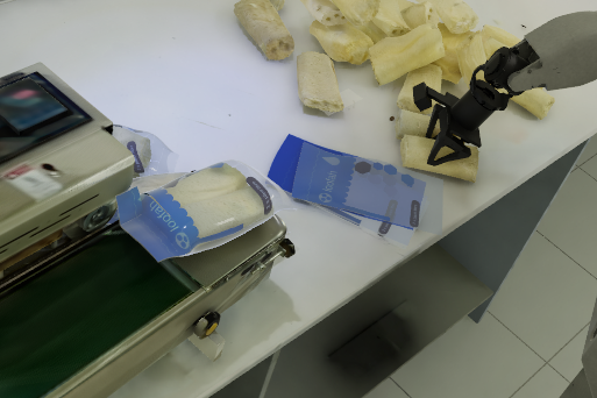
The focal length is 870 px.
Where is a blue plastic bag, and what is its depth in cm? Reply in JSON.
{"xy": [365, 184], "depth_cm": 149.5}
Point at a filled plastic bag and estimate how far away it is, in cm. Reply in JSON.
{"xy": [240, 199], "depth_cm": 111.5}
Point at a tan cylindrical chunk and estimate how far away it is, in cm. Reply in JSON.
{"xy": [263, 12], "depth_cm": 170.3}
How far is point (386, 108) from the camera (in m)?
1.674
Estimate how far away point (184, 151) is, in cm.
146.2
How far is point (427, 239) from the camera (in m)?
1.453
